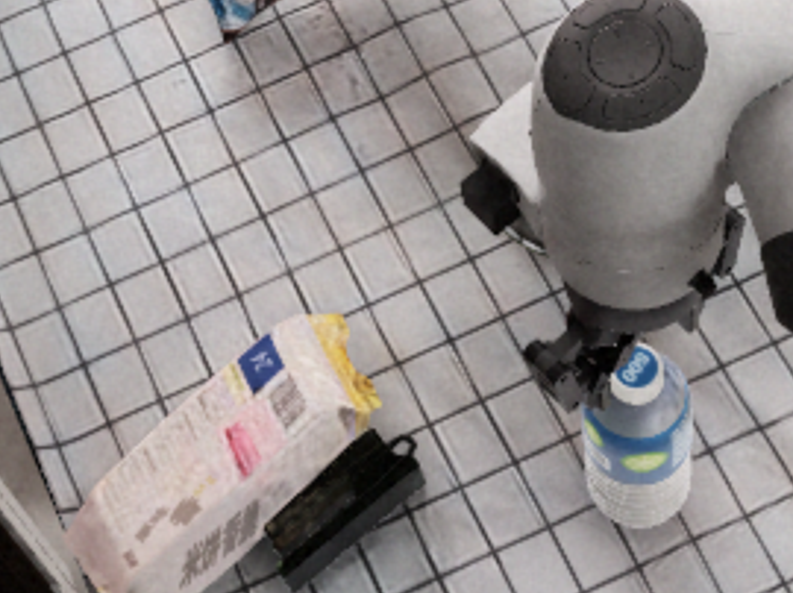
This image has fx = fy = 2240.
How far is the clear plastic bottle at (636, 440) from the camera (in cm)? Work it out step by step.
Physical size: about 6.3 cm
Opposite edges: (584, 440), (693, 440)
Size in pixels = 693 - 584 = 109 px
Distance from the camera = focal length * physical size / size in pixels = 2240 * 6.3 / 109 = 129.5 cm
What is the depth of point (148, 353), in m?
1.52
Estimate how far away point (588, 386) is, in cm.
119.2
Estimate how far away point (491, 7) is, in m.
1.62
